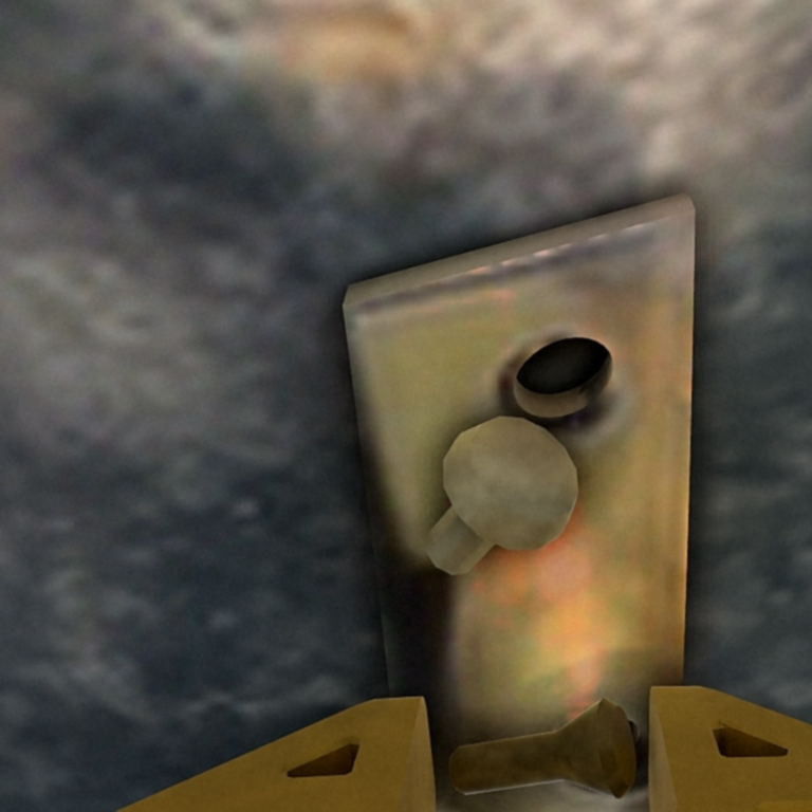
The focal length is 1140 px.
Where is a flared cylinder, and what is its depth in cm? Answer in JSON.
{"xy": [598, 763], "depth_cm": 9.0}
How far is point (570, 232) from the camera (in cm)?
8.5
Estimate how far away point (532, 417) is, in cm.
9.0
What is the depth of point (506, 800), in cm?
11.3
